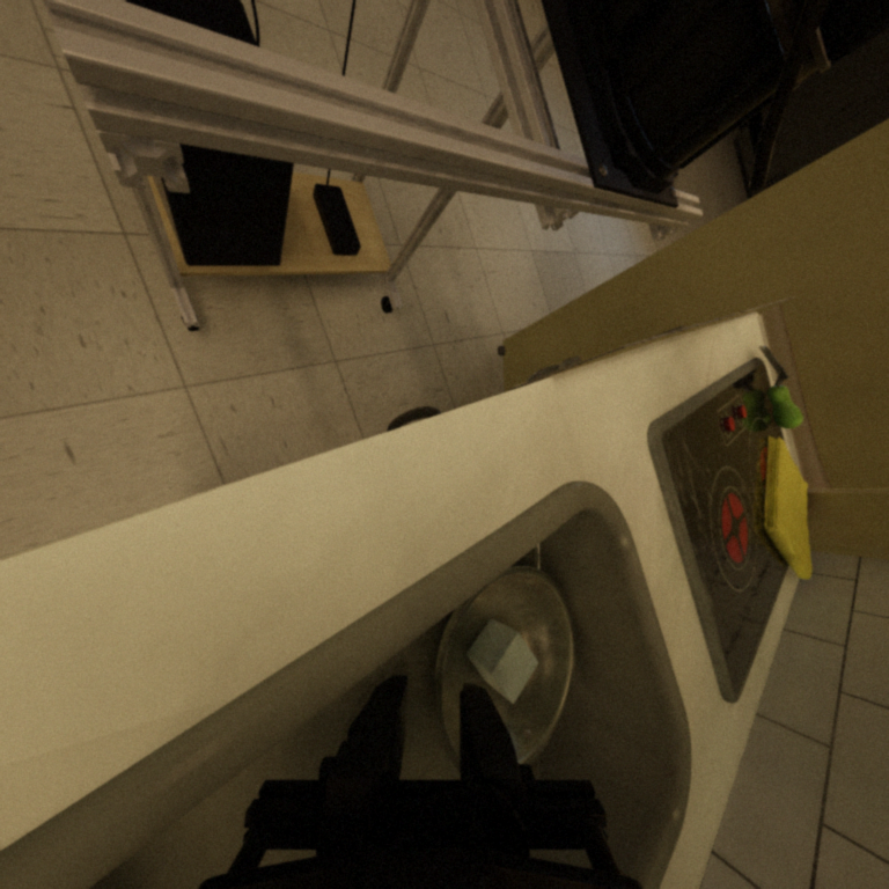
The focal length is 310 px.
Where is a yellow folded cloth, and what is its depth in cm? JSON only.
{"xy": [793, 522], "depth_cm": 29.4}
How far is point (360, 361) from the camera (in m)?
0.809
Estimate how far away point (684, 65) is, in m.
0.180
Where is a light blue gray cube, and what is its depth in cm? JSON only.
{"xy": [493, 651], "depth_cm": 16.6}
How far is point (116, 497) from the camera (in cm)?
54.4
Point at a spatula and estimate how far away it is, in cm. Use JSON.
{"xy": [784, 406], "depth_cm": 30.6}
